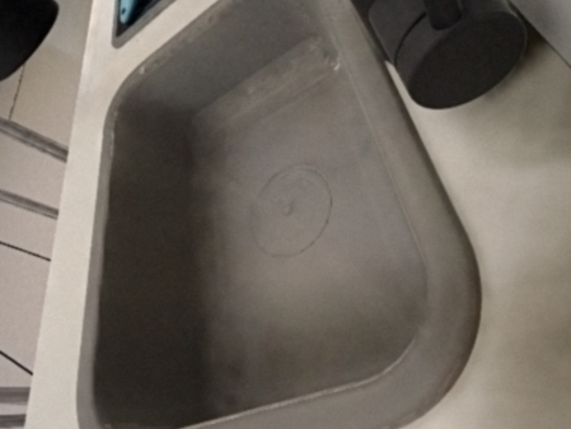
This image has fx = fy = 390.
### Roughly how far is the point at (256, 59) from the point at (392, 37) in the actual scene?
182 millimetres

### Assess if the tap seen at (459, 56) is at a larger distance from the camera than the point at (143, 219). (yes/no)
No

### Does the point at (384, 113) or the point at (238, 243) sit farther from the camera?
The point at (238, 243)

